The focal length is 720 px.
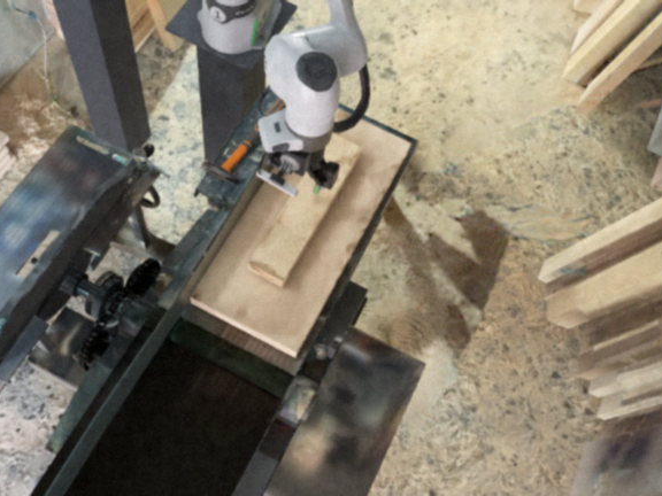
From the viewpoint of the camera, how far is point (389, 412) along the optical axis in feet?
4.84

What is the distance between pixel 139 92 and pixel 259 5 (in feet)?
2.83

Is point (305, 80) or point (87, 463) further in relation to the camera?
point (87, 463)

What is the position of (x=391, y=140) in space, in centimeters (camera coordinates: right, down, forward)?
(13.9, -24.8, 166.1)

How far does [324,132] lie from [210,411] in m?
0.58

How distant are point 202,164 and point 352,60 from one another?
1.631 ft

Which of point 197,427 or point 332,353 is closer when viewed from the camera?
point 197,427

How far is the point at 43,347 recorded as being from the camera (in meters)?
1.49

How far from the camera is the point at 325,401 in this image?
57.89 inches

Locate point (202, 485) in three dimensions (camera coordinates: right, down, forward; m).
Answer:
(-0.237, 0.439, 1.329)

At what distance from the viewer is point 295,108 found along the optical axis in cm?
118.8

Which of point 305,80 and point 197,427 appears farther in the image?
point 197,427

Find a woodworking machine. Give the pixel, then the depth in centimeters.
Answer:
(297, 429), 143.9 centimeters

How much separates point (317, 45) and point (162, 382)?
2.308ft

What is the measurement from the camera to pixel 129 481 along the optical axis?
1.32 metres

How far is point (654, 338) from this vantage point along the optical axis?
2.10 metres

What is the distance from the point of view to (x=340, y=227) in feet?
5.08

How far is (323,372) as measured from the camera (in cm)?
150.5
